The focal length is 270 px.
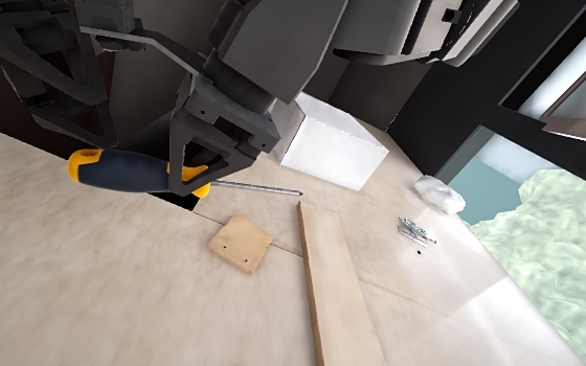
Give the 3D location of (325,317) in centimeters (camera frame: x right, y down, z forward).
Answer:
(3.8, 15.8, 31.9)

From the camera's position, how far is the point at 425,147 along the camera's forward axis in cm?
124.5

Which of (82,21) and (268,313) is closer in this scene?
(82,21)

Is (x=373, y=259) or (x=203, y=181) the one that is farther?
(x=373, y=259)

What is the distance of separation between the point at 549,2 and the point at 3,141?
149.1 cm

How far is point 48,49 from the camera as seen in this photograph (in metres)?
0.199

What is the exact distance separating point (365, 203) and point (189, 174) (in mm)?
516

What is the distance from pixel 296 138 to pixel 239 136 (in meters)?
0.395

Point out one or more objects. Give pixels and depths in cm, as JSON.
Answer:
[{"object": "small tan wood block", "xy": [242, 233], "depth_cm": 37.2}, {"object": "white box", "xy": [339, 141], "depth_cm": 60.6}, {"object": "white bag", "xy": [446, 199], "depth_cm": 83.8}, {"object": "long pale wooden strip", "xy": [353, 362], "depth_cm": 28.9}]

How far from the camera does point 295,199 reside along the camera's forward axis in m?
0.530

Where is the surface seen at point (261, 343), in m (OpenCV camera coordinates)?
(-0.033, 0.164, 0.272)

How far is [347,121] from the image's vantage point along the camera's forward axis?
27.71 inches

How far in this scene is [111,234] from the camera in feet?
0.938

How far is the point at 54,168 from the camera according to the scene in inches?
12.53

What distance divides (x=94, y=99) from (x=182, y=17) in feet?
6.256

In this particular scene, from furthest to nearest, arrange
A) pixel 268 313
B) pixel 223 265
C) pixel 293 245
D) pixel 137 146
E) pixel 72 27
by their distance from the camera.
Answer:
pixel 137 146
pixel 293 245
pixel 223 265
pixel 268 313
pixel 72 27

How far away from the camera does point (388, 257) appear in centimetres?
51.5

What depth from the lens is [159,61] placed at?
1.635 m
